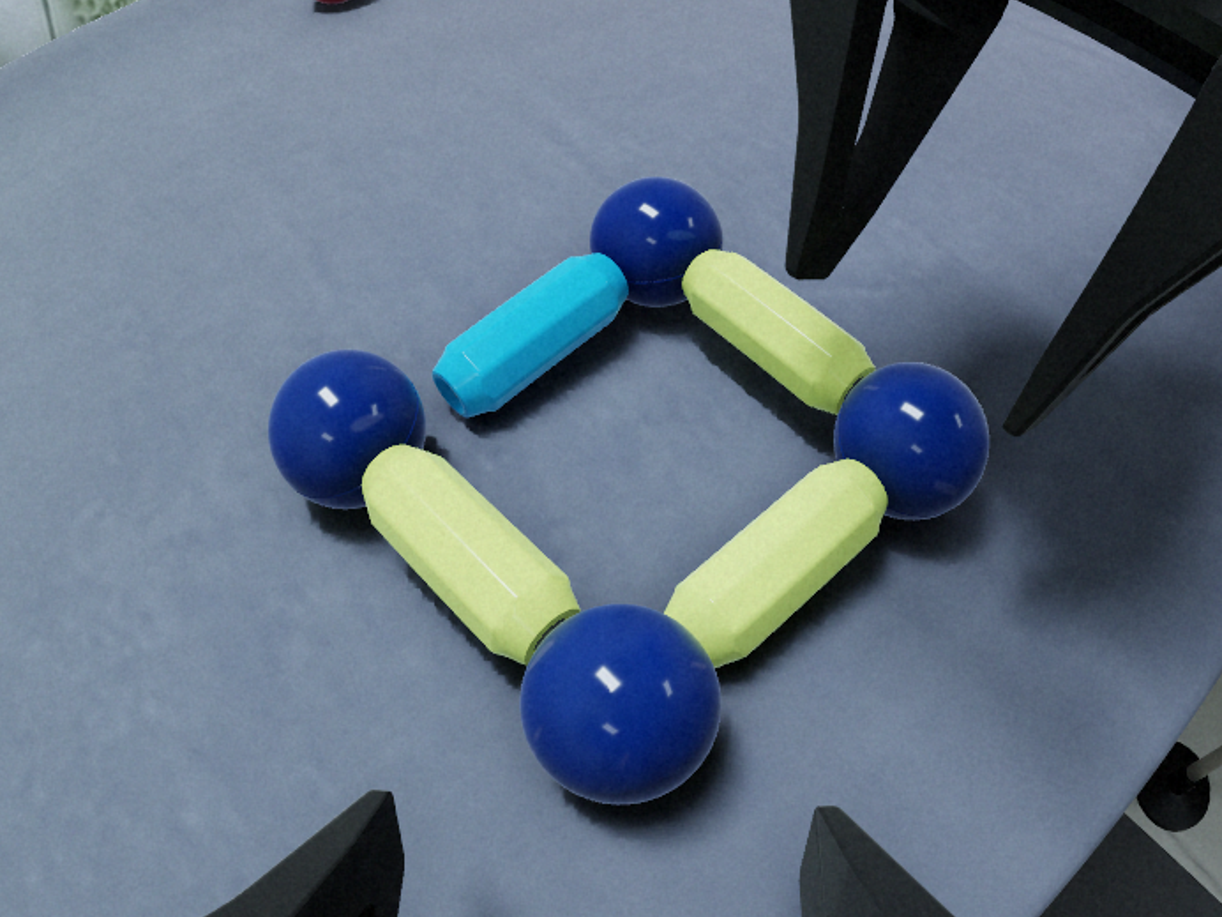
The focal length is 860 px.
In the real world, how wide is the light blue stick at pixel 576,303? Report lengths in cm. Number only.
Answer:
1.9
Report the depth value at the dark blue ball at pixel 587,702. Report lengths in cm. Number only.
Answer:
13.0
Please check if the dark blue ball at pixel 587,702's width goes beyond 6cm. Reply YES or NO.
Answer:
NO
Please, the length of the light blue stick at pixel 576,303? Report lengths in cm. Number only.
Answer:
5.2
